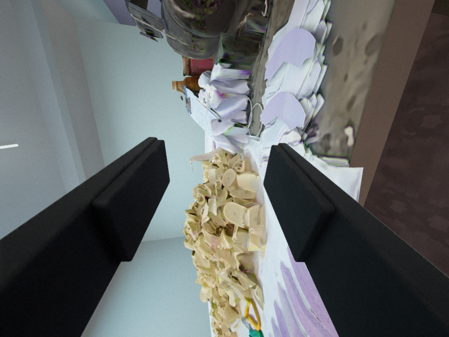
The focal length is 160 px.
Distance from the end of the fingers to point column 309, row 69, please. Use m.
0.165 m.

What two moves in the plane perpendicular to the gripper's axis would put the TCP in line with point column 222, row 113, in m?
Right by 0.009 m, down by 0.038 m.

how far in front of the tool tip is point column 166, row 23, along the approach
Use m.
0.321 m.

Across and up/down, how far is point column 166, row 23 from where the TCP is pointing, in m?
Left by 0.095 m, up by 0.126 m.

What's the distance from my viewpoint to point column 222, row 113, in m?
0.378 m.

